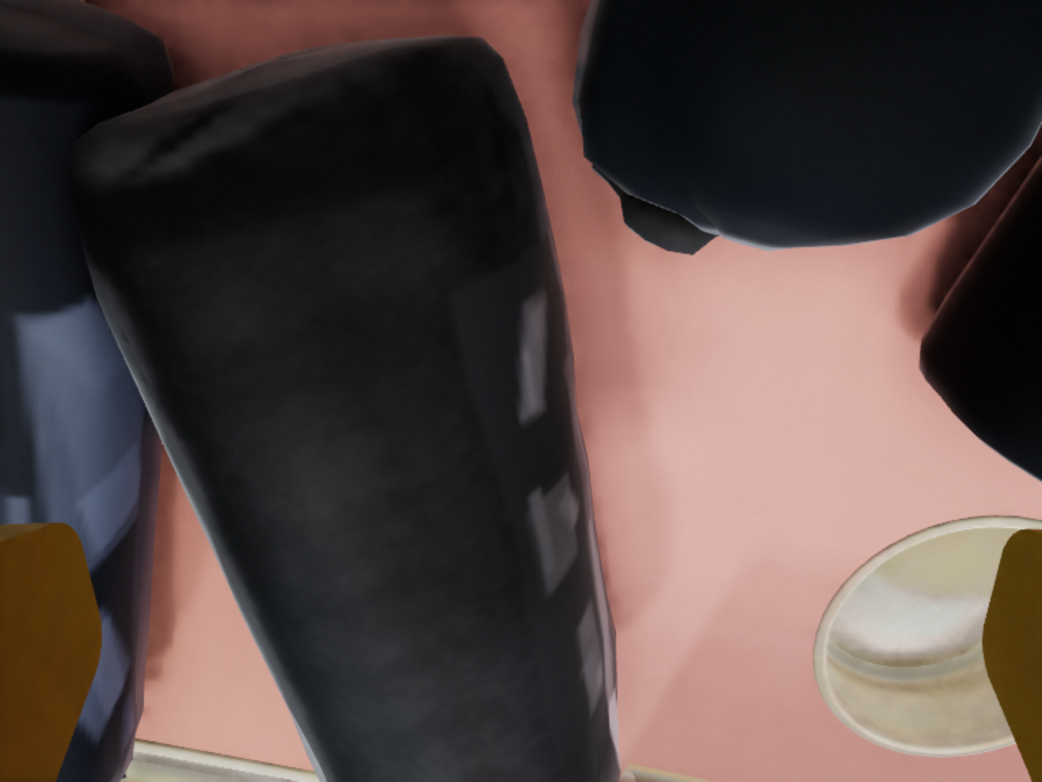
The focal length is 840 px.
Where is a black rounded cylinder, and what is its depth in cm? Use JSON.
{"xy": [244, 223], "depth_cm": 12.2}
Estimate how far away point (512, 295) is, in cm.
13.9
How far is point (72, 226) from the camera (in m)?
0.13
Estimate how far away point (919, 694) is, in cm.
24.5
